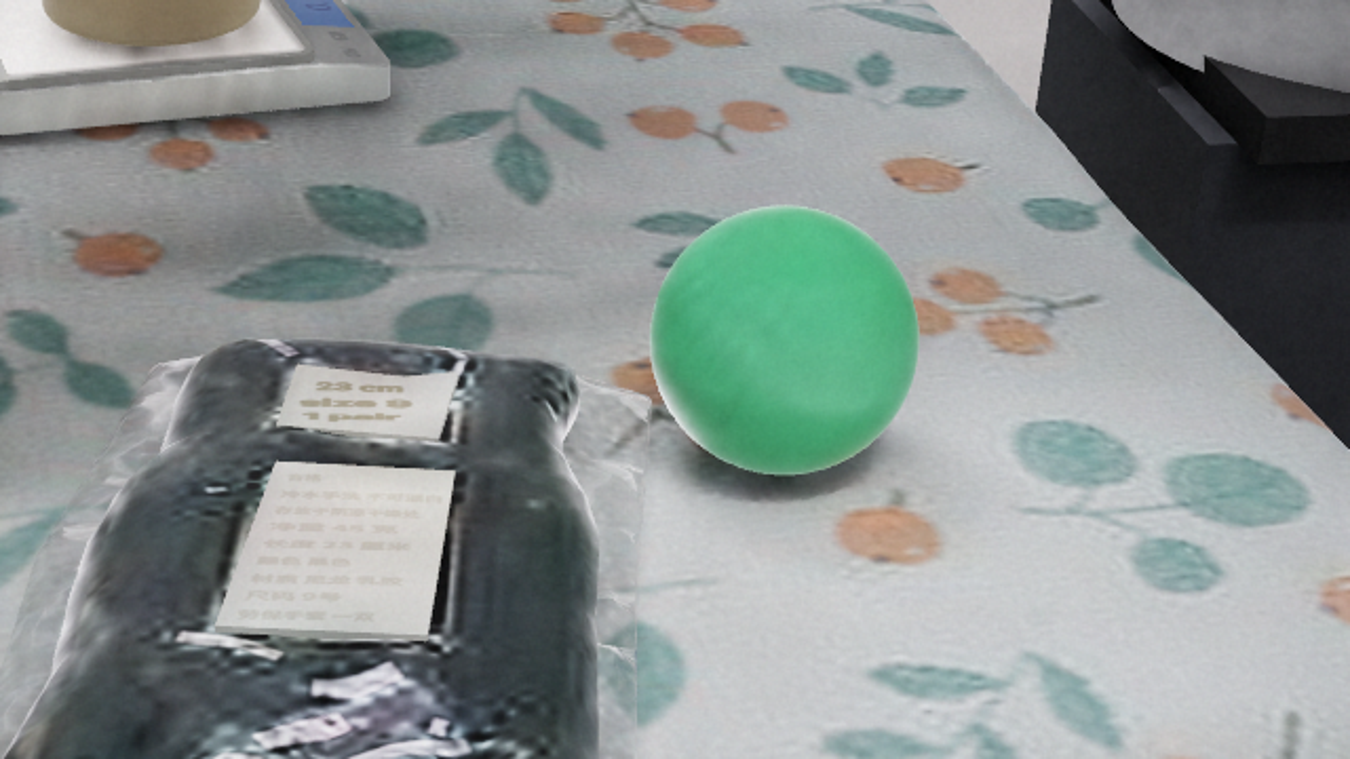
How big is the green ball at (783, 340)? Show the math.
True size: about 6.0 cm
Edges: (689, 435), (879, 245)
Size in pixels = sqrt((879 - 689)^2 + (435 - 245)^2) = 269 px
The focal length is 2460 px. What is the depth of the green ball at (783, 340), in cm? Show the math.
Depth = focal length * true size / size in pixels = 2460 * 6.0 / 269 = 54.9 cm
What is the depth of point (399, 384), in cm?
55.3
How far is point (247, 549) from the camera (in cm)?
49.2
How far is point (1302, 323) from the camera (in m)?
0.802
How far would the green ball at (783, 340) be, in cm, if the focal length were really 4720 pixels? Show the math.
Depth = focal length * true size / size in pixels = 4720 * 6.0 / 269 = 105.3 cm
